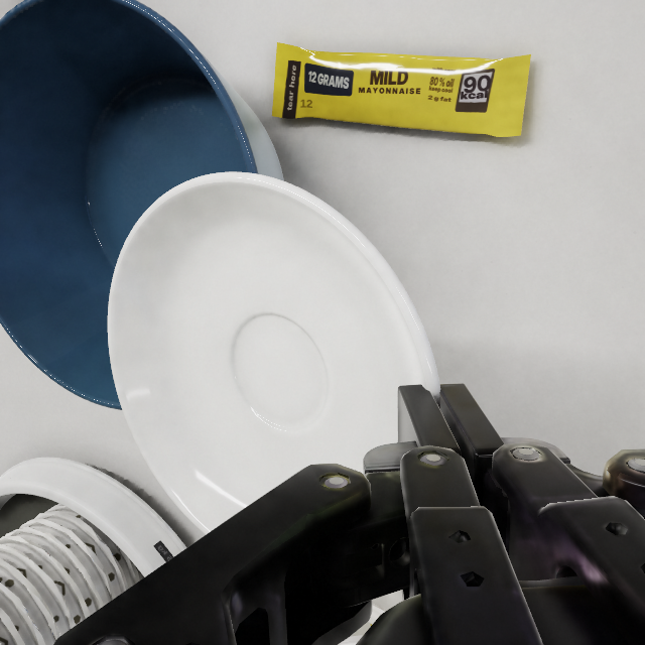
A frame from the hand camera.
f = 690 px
Q: does the yellow packet at pixel (485, 96) sit further than 23 inches away from the lens
A: nope
Q: So how far away from us is the spot at (477, 600) in this picture? Roughly is fine.
A: ~3 inches
Q: Please verify whether the lens is less than 7 inches from the spot at (167, 171).
A: nope
Q: Give the range difference of the spot at (148, 113) relative to the spot at (279, 474). Roughly is fine.
A: ~5 inches
Q: Does the spot at (167, 456) fall at a range of less than 7 inches from the camera?
A: nope
Q: Find the depth of the spot at (292, 158). Roughly is fine.
A: ~12 inches
Q: Depth to the spot at (638, 1), please. Roughly is fine.
A: ~9 inches
